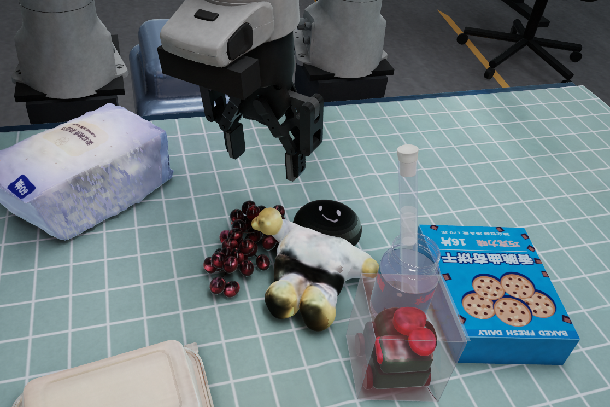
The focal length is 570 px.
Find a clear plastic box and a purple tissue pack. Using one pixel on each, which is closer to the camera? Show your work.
Clear plastic box: pixel (423, 333), depth ~ 51.2 cm
Purple tissue pack: pixel (89, 161), depth ~ 66.3 cm
Compare the depths: 51.2 < 66.3
Answer: clear plastic box
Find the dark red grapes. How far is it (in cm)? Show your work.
Pixel: (234, 243)
Opposite edges: (219, 239), (269, 266)
Size in pixels = sqrt((269 - 219)**2 + (266 - 239)**2) = 57 px
Actual size ~ 7.1 cm
Distance from the camera = focal length * actual size / size in pixels = 570 * 7.1 / 57 = 71.0 cm
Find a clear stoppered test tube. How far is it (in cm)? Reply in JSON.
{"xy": [404, 198], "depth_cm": 56.9}
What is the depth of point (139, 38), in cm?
109.8
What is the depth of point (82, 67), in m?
0.913
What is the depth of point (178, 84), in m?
1.015
